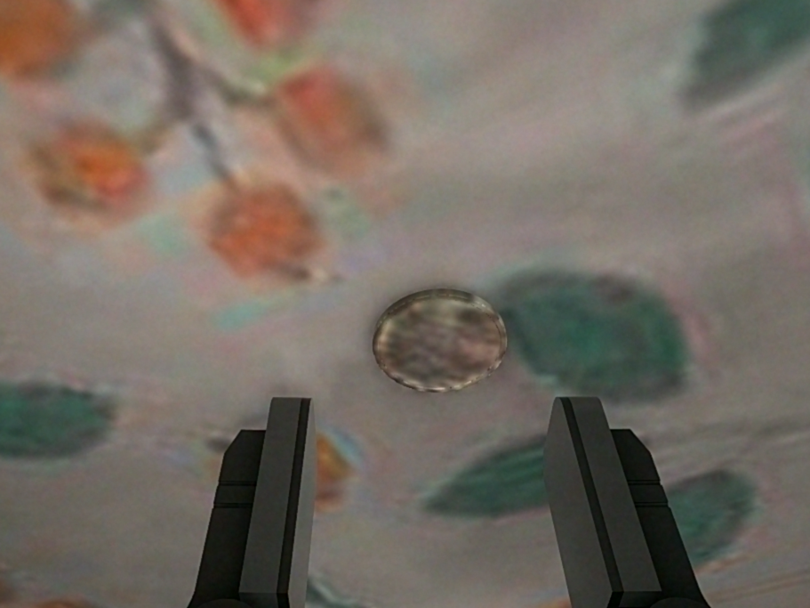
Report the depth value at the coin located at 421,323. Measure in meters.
0.142m

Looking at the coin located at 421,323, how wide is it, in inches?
1.0in

